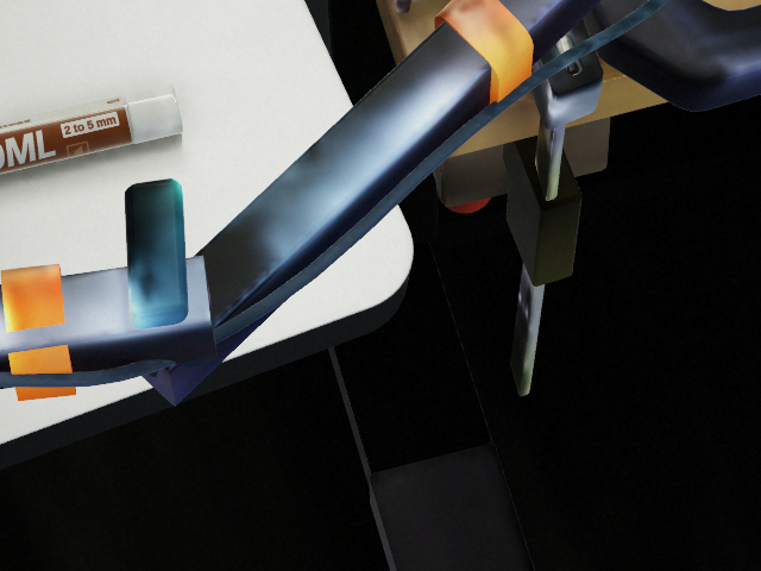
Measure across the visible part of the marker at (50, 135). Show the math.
Real size ≈ 1.7 cm
Opposite edges: (45, 113), (56, 161)
Apparent size = √((56 − 45)² + (161 − 113)²) = 49 px
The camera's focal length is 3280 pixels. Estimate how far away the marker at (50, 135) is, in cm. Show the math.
Distance = focal length × real size ÷ apparent size = 3280 × 1.7 ÷ 49 = 113.8 cm
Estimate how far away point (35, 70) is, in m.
1.175
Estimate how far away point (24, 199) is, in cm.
115.4
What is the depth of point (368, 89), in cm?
168.1
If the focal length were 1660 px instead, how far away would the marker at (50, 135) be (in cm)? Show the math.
Distance = focal length × real size ÷ apparent size = 1660 × 1.7 ÷ 49 = 57.6 cm
